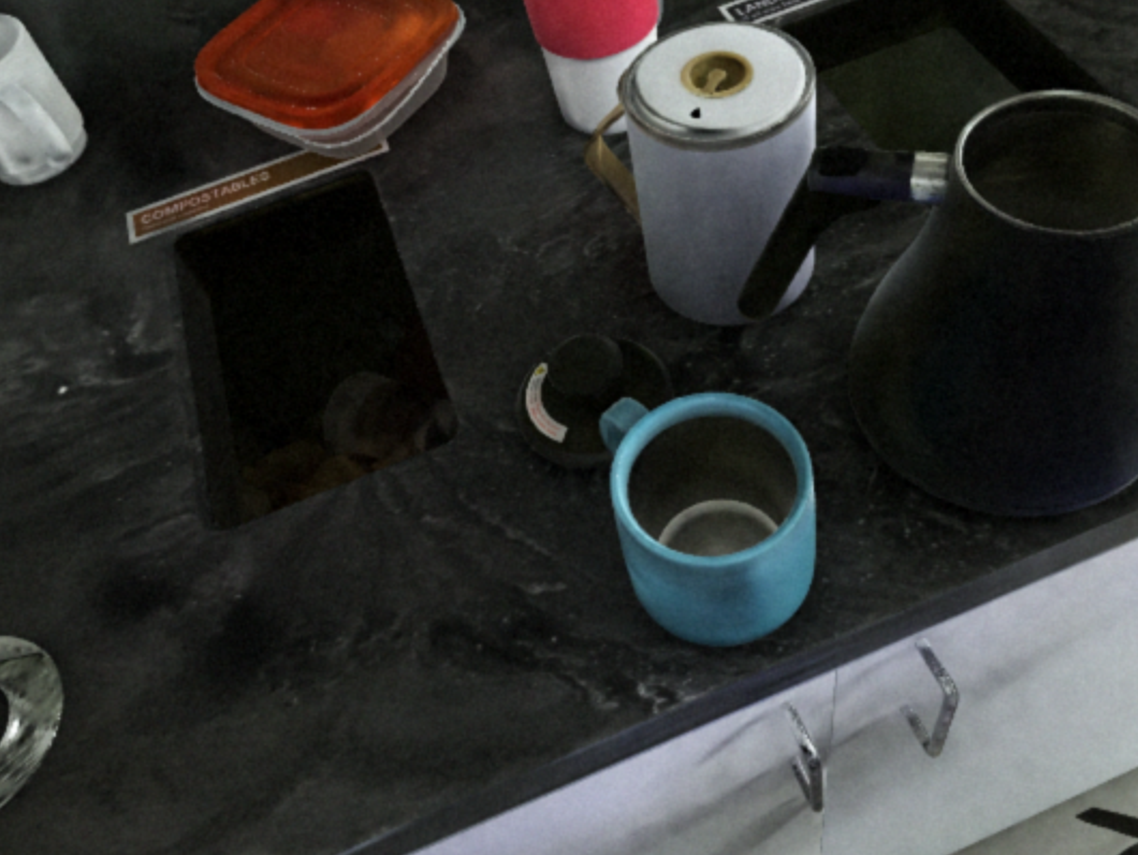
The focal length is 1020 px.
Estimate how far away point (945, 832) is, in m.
1.042
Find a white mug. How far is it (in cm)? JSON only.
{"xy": [11, 104], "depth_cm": 65.6}
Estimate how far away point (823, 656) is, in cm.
46.5
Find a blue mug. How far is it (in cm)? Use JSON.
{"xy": [694, 559], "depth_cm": 39.0}
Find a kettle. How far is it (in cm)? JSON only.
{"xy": [1051, 237], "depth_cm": 37.0}
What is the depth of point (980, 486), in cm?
45.3
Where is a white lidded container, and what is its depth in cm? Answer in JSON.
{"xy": [701, 187], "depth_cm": 48.2}
